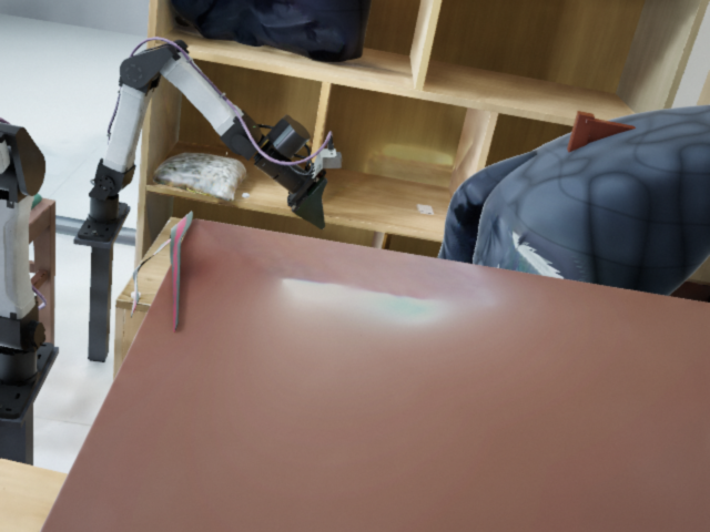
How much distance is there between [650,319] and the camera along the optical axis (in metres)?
1.115

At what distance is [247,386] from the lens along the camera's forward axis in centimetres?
82.6

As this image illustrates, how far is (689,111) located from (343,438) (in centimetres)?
104.0

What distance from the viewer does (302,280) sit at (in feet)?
3.422

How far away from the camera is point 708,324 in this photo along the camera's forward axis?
113.4 centimetres

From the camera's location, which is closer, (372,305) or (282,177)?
(372,305)

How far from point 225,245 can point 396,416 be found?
388mm

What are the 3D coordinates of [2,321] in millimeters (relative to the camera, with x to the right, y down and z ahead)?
(-525, 83, 1222)

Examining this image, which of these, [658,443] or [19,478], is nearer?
[658,443]

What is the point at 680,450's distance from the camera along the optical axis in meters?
0.856

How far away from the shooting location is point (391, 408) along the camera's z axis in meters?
0.834

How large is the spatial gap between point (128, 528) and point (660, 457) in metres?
0.529

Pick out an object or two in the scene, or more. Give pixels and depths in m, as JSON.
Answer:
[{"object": "wooden chair", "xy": [588, 131], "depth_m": 1.490}, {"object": "striped strap", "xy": [176, 231], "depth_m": 1.100}]

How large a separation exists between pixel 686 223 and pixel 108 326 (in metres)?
1.343

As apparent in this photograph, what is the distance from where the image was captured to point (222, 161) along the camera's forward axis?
2.086 meters

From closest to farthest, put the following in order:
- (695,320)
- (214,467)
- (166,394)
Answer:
1. (214,467)
2. (166,394)
3. (695,320)

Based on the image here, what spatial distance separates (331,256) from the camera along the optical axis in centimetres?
111.9

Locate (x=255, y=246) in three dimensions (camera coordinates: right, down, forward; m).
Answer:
(-0.134, -0.026, 1.107)
